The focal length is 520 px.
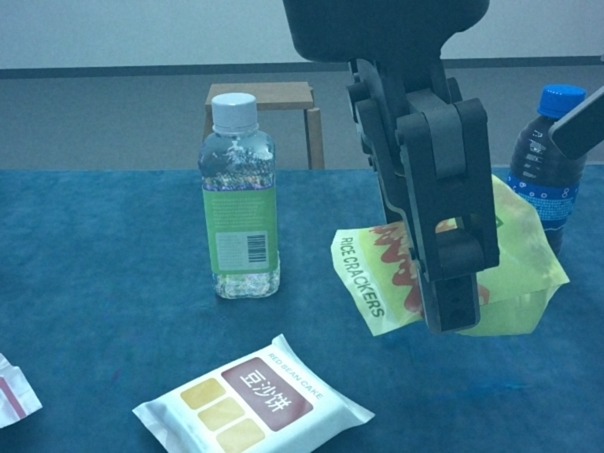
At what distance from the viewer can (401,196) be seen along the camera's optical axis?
0.641 ft

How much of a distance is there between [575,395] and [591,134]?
18.0 centimetres

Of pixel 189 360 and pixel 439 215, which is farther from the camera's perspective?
pixel 189 360

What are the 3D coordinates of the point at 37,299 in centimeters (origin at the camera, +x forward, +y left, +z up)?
(44.2, 22.5, -6.2)

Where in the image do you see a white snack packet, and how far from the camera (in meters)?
(298, 416), 0.297 meters

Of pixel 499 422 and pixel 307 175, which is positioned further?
pixel 307 175

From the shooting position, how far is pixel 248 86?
212.0cm

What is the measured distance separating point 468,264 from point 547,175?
0.892ft

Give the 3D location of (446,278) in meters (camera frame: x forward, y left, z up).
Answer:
(0.177, -0.049, -0.018)

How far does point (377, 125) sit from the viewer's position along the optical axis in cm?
19.9

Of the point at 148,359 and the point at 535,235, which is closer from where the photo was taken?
the point at 535,235

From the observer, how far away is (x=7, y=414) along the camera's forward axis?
0.30 metres

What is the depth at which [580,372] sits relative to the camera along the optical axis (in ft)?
1.19

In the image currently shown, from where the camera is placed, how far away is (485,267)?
0.18m

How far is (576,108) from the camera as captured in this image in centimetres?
26.9

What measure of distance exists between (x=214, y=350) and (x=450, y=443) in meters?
0.17

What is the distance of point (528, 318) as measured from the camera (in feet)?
0.76

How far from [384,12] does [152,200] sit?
486 mm

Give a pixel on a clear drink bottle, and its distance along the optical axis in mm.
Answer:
(241,259), 417 mm
